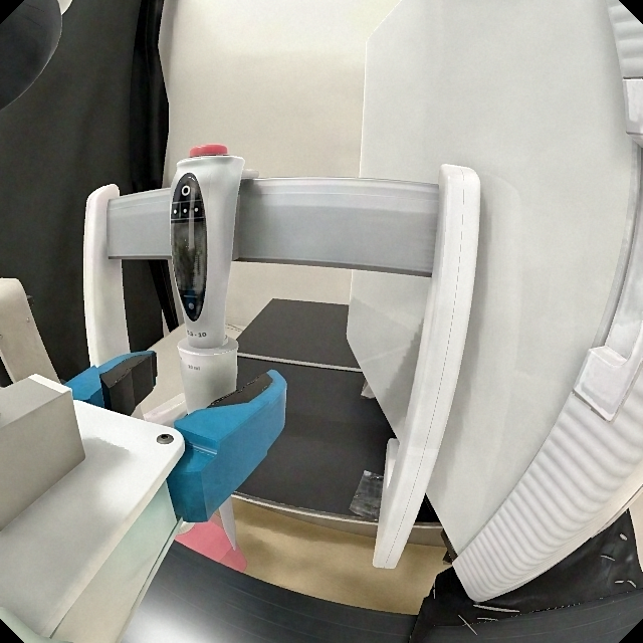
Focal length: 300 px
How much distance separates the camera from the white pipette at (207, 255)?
0.140 m

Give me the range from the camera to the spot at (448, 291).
0.139 m

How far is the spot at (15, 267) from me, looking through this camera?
0.415 m

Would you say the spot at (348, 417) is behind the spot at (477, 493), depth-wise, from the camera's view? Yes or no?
Yes

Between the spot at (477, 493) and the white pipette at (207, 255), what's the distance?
0.204 m

